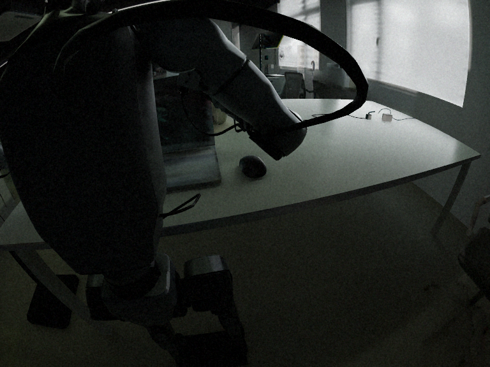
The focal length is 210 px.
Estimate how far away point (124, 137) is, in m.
0.16
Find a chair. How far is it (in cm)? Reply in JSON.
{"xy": [467, 256], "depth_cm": 49.4}
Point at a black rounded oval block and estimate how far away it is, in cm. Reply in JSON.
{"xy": [256, 169], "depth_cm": 53.3}
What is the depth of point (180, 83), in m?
0.44
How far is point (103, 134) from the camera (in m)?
0.15
